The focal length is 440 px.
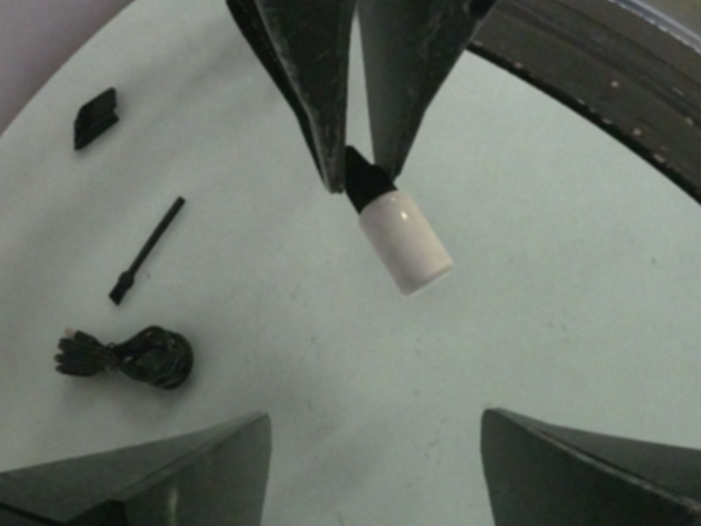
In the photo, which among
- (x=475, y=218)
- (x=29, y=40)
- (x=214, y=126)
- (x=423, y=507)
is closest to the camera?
(x=423, y=507)

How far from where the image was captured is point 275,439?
0.20 meters

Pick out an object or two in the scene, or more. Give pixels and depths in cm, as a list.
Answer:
- black coiled cable (96,359): 22.2 cm
- black guide comb (104,106): 32.7 cm
- small black cleaning brush (122,286): 25.4 cm
- small white oil bottle (392,222): 13.6 cm

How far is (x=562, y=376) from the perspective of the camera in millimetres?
176

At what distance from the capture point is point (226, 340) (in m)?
0.22

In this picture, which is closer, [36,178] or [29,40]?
[36,178]

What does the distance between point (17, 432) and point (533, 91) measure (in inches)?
16.62

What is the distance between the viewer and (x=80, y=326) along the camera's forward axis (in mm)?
257

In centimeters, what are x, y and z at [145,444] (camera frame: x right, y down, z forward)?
(-3.6, 3.1, 6.6)

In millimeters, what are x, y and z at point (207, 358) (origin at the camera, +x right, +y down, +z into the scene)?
(-77, 50, 223)

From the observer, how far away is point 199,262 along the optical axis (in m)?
0.25

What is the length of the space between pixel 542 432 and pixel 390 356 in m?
0.13

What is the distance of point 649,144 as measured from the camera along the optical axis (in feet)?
0.66

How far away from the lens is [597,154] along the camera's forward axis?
21.1 cm

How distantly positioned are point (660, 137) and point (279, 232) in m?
0.23

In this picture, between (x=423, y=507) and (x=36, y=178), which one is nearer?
(x=423, y=507)

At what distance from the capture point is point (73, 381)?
24.3cm

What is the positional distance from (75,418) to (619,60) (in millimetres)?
419
